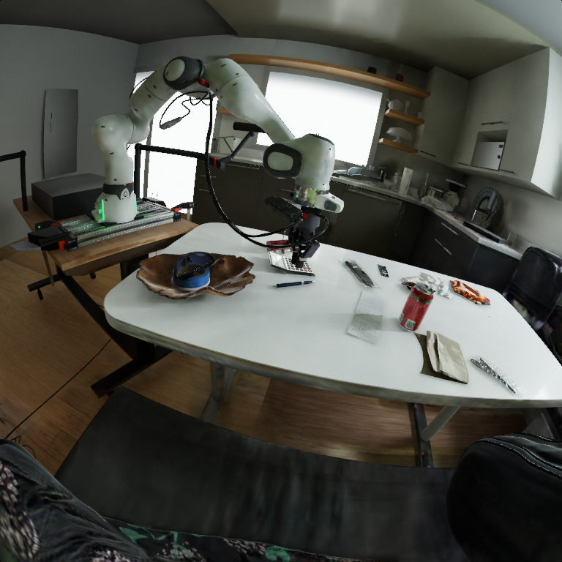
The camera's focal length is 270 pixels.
Between the red white packet at (479,298) and point (32,312), the greater distance from the camera belongs to point (32,312).
Of the two, the calculator at (286,264) and point (272,419), the farther is point (272,419).
In the real scene, the red white packet at (479,298) and the brown bowl at (219,276) are separated by 102 centimeters, point to point.
The distance from the calculator at (286,264) to the long white receipt at (371,328) is 35 centimeters.
The brown bowl at (219,276) is at a depth of 73 centimeters.
The distance from the camera to the small transparent wrapper at (478,364) is 57 centimeters.
Relative to the camera, the long white receipt at (371,328) sits at a depth of 66 centimeters.
Seen from the camera, the red soda can at (418,309) lies at a depth of 64 centimeters.
